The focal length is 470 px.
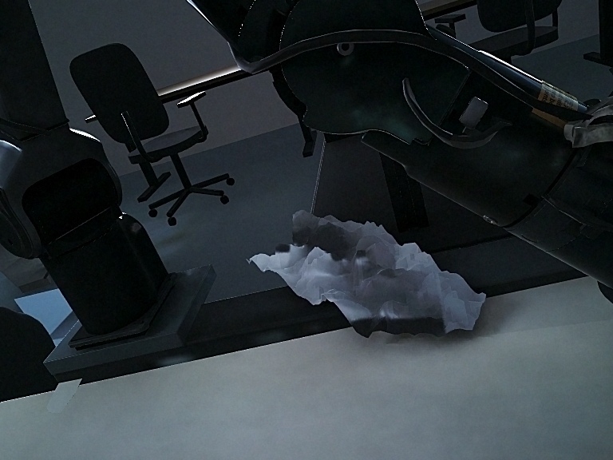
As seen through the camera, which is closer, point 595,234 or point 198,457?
point 595,234

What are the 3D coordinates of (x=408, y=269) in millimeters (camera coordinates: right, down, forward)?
(83, 32, 384)

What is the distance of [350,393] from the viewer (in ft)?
1.041

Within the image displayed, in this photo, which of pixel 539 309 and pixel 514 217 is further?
pixel 539 309

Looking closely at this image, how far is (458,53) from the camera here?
14.4 cm

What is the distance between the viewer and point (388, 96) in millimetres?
168

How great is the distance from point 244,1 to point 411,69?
0.222ft

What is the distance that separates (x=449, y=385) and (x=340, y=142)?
56.3 cm

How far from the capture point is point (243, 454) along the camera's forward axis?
29.9 cm

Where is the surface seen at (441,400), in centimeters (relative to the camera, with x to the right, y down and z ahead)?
(8.3, 10.5, 29.0)

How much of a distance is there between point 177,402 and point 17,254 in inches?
6.93

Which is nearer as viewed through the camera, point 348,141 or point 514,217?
point 514,217

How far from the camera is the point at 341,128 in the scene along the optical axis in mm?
174

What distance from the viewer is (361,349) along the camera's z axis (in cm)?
35.2

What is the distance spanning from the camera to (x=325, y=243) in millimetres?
463

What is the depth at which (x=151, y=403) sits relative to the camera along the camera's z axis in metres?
0.370

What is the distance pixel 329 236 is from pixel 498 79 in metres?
0.325

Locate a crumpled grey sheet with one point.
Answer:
(324, 254)
